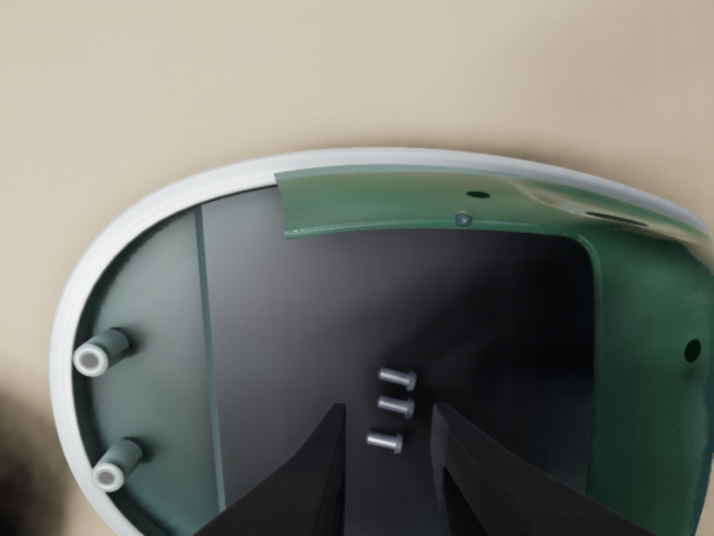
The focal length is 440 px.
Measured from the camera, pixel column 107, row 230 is 4.5 in away.
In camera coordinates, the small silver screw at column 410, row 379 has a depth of 4.7 in.
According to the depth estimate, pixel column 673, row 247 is 3.6 in from the camera.
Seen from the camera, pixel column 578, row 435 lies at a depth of 5.3 in.
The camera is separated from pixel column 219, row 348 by 4.8 in.
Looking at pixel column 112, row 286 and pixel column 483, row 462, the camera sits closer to pixel column 483, row 462.
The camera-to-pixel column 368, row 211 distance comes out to 3.4 in.
